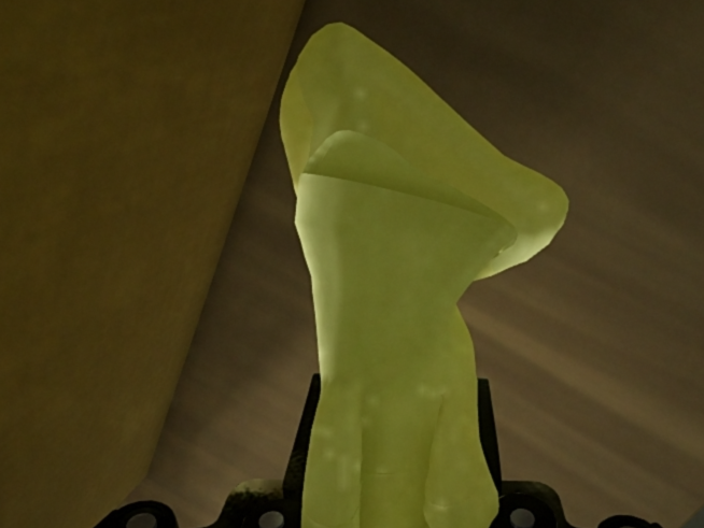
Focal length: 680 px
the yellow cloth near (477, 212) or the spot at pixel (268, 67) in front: The yellow cloth near (477, 212).
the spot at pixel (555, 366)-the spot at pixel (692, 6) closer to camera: The spot at pixel (692, 6).
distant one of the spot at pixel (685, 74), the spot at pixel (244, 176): The spot at pixel (244, 176).
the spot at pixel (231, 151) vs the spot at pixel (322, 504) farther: The spot at pixel (231, 151).
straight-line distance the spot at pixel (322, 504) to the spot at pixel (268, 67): 201 mm.
